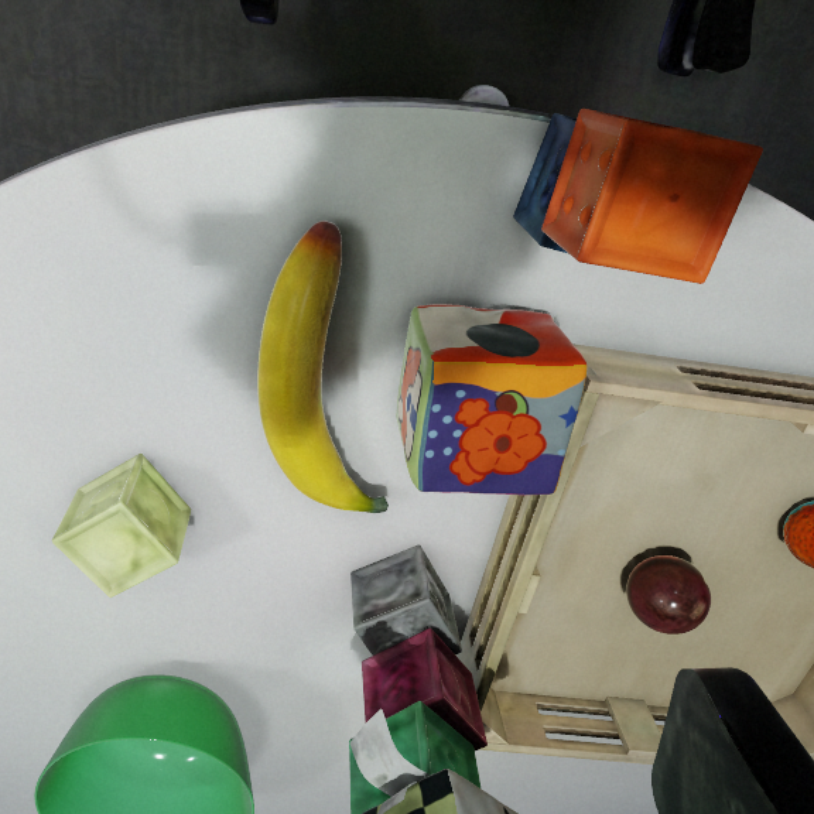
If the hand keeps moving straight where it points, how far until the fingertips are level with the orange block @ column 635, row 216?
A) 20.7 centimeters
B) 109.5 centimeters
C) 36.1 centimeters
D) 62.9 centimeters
A) 20.7 centimeters
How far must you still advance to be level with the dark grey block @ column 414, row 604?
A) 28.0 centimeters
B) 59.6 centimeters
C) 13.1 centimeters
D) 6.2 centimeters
A) 28.0 centimeters
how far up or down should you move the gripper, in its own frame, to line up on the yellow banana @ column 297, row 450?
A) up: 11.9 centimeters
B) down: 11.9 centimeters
B) down: 11.9 centimeters
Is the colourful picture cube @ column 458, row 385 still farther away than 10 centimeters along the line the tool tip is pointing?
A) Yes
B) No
A) Yes
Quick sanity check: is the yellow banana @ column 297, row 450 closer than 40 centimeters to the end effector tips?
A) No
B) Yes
B) Yes
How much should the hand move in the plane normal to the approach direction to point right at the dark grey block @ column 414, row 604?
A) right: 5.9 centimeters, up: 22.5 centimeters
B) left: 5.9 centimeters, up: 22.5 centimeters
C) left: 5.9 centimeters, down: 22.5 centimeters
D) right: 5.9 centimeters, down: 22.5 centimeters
D) right: 5.9 centimeters, down: 22.5 centimeters
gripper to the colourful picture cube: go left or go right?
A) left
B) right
B) right
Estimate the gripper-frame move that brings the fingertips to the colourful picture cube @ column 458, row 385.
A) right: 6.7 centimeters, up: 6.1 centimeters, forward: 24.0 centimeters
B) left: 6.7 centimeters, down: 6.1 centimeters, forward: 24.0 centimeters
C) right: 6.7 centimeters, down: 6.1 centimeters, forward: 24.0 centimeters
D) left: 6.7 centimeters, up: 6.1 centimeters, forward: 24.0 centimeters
C) right: 6.7 centimeters, down: 6.1 centimeters, forward: 24.0 centimeters
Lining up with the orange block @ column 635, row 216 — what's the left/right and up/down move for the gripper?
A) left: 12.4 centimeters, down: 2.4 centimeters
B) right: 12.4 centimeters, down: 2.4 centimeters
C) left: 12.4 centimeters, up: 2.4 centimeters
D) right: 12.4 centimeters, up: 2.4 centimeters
D) right: 12.4 centimeters, up: 2.4 centimeters
